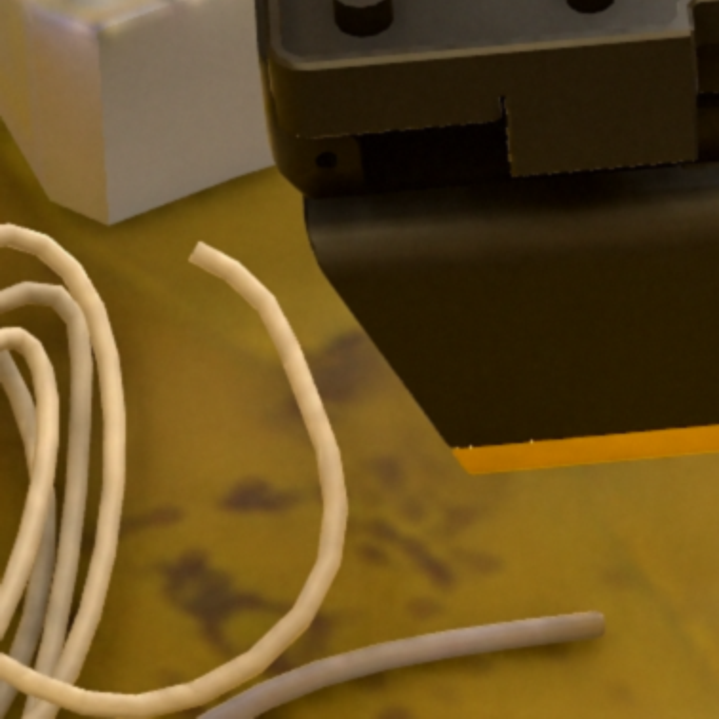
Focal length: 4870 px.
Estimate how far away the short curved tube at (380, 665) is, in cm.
62.8
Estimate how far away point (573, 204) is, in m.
0.513
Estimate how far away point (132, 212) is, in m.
0.677
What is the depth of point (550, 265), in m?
0.514
